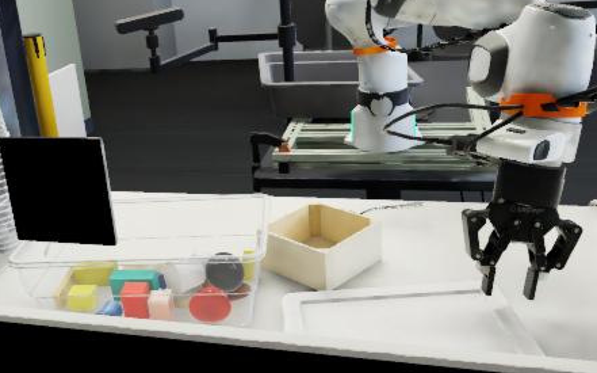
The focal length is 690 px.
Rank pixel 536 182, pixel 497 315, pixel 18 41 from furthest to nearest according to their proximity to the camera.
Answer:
pixel 18 41 → pixel 497 315 → pixel 536 182

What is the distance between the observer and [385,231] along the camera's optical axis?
1.156 meters

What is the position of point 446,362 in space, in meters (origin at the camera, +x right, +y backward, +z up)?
(0.131, -0.661, -0.159)

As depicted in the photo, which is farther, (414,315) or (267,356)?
(414,315)

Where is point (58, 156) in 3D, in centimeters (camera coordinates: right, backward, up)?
(-23.8, -66.0, 2.9)

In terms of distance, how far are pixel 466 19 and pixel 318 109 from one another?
88.4cm

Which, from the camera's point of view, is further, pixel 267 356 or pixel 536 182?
pixel 536 182

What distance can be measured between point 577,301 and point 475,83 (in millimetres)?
309

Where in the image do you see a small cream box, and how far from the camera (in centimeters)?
[309,235], 113.4 centimeters

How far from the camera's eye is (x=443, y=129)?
1809 mm

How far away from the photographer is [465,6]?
3.489ft

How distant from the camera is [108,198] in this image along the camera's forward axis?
668 millimetres

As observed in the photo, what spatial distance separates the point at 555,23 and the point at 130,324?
57.2cm

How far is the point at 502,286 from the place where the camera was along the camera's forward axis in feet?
3.235

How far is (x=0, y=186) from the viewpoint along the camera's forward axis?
1.086 meters

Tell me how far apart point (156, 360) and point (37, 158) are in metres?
0.244

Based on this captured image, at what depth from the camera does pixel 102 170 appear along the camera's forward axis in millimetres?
657

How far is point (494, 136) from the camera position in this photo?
0.812 metres
